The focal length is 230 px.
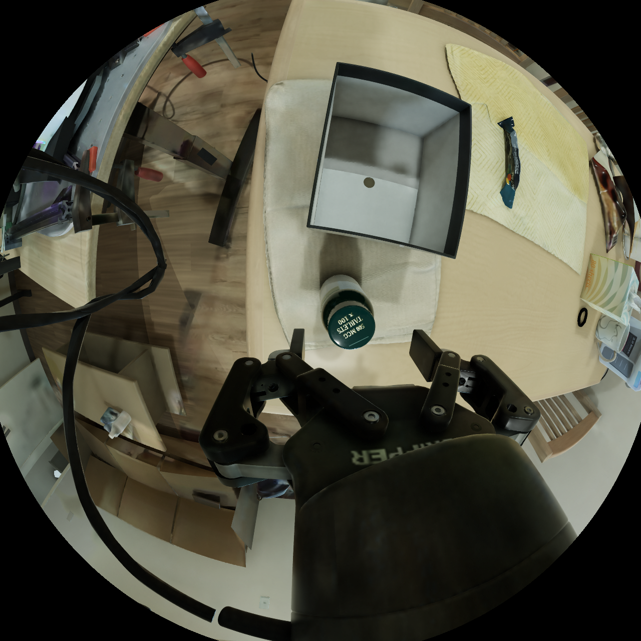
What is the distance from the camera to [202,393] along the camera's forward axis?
131.2cm

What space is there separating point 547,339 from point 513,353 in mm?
119

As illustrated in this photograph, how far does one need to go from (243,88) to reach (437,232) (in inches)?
49.60

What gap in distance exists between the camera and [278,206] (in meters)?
0.24

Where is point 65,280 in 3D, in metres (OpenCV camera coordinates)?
(-0.442, -0.070, 0.219)

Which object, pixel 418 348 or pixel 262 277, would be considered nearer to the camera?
pixel 418 348

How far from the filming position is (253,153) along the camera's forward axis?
2.496 feet

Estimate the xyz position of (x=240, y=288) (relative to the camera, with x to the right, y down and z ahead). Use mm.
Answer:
(-386, -156, 1068)

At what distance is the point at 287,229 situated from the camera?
0.831 feet

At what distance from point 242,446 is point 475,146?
395 mm

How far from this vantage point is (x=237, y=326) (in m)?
1.14

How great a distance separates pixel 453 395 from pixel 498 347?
362 mm

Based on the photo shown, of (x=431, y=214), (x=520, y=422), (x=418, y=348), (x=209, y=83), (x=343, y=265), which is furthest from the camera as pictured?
(x=209, y=83)

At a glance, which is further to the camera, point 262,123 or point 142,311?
point 142,311

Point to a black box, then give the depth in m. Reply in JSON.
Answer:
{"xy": [423, 140], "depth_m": 0.204}

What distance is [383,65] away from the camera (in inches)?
6.55

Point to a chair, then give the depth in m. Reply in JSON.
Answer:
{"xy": [534, 437], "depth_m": 0.451}

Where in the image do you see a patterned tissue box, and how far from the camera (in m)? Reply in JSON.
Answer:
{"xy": [581, 296], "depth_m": 0.283}

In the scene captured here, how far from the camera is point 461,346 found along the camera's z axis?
0.32 metres

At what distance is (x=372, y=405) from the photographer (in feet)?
0.25
